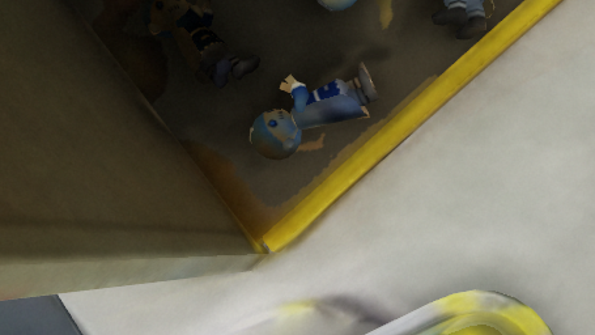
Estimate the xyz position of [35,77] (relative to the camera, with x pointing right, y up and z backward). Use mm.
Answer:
(-95, 32, -219)

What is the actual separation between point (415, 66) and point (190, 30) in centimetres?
10.9

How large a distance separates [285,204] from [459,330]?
0.105 metres

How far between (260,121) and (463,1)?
0.341 ft

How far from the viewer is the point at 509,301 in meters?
0.219

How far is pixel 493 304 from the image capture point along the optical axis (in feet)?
0.726

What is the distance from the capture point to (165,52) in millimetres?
308

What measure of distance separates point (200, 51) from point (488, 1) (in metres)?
0.135

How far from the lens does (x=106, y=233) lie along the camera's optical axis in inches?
6.86

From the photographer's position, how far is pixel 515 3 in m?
0.250

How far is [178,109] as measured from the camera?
301mm

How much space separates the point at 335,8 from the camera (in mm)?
265

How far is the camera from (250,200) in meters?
0.281

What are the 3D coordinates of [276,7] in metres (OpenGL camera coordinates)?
(-0.008, 0.080, -0.290)

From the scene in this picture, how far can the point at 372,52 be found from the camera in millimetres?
270

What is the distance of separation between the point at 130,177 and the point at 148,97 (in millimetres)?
100

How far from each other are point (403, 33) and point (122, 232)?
6.35 inches

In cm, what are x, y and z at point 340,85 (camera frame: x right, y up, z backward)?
(2.1, 3.6, -24.7)
